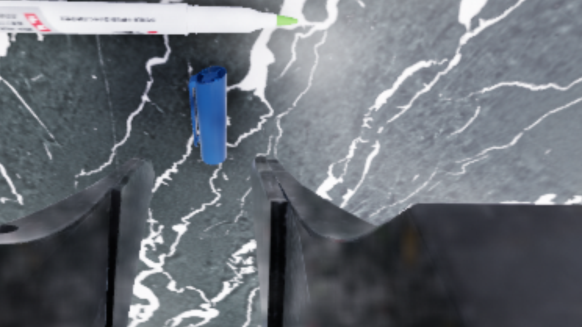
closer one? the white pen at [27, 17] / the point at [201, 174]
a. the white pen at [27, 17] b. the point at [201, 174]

a

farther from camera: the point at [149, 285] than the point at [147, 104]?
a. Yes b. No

a

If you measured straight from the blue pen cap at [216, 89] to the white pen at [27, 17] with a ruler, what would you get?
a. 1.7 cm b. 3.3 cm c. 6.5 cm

c

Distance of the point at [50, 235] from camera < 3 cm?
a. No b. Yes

a

